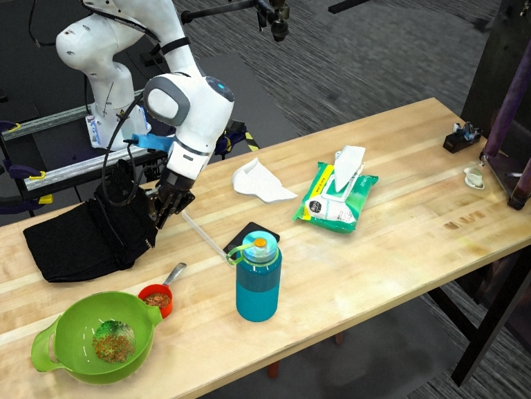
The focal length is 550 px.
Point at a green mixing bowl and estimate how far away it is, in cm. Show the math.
Position in the image: (81, 332)
Edge pixels: (51, 324), (150, 349)
Size in the image = √((150 − 51)² + (349 − 324)²) = 102 px
Actual size ≈ 19.9 cm
Distance = focal length × actual size ÷ size in the image = 550 × 19.9 ÷ 102 = 107.3 cm
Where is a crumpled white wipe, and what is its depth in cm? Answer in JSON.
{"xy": [252, 185], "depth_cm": 142.7}
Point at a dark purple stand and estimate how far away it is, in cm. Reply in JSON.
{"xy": [501, 167], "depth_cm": 154.0}
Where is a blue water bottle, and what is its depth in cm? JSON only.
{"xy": [252, 303], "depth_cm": 112.1}
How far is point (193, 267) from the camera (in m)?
1.276
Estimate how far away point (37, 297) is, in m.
1.199
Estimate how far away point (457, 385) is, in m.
2.103
